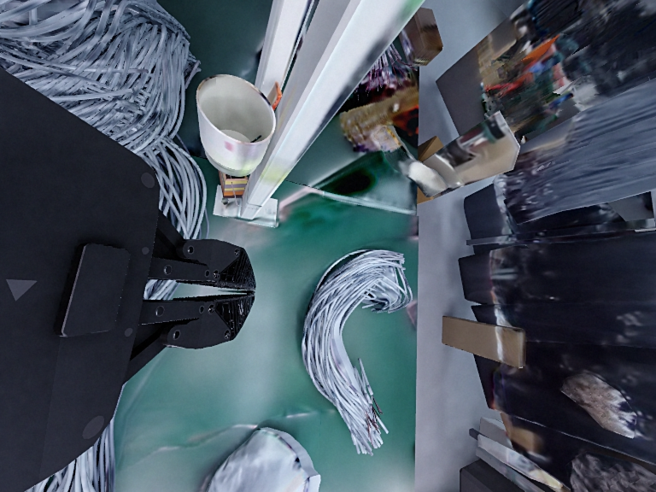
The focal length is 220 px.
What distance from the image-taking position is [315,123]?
0.642 feet

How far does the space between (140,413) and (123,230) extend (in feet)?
1.879

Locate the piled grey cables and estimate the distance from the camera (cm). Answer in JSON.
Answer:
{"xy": [16, 36], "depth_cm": 29.1}

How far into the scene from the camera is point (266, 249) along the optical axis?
0.561m

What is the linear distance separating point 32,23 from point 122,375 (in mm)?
517

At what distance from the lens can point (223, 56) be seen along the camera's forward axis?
558 mm

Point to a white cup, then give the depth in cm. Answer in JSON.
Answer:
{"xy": [225, 113], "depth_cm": 27.6}

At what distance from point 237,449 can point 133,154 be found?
64.6 centimetres

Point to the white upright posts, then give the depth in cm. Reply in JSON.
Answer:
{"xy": [347, 29], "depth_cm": 12.2}

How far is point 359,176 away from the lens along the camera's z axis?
28.21 inches

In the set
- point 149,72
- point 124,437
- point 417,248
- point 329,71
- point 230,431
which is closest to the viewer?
point 329,71

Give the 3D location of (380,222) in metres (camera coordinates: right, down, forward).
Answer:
(0.175, -0.078, 0.739)

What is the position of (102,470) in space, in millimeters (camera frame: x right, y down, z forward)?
(-383, 380, 375)

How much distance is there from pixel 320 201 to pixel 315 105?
18.45 inches

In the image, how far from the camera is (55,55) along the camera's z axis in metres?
0.330

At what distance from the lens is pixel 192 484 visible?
449 millimetres

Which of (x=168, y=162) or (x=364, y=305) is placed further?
(x=364, y=305)

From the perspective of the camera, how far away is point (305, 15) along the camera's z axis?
238 mm

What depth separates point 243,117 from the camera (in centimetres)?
28.5

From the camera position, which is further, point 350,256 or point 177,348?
point 350,256
